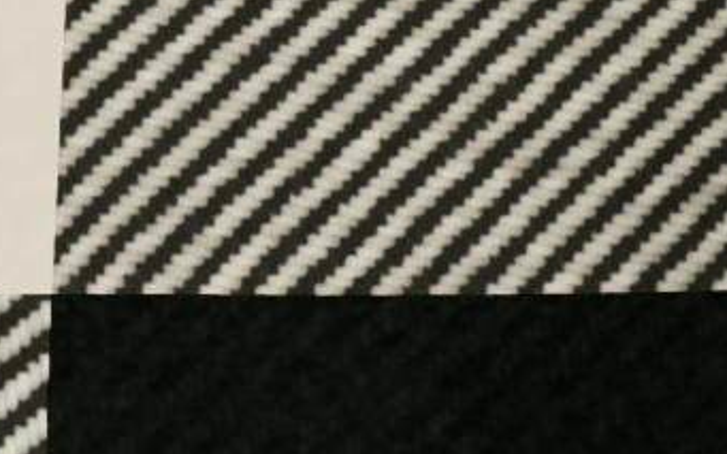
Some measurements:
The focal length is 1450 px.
- What's the 3D distance the spot at (41, 118) to the spot at (26, 79)? Tell me briefly.
- About 0.4 cm apart.
- Please tell me the depth of the spot at (640, 352) as seen from the camera. Tell me briefly.
- Its depth is about 12.4 cm.
- how far between the spot at (124, 342) and the spot at (433, 371)
Tell me briefly.
- Estimated: 2.7 cm.
- From where this photo was taken, how far away is the spot at (124, 342)? Tell me briefly.
- Maybe 12.7 cm.
- the depth at the spot at (632, 448)? Tell me briefly.
- Somewhere near 12.4 cm.
- What distance separates the spot at (433, 371) from the camera? Tell me briefly.
- Roughly 12.5 cm.
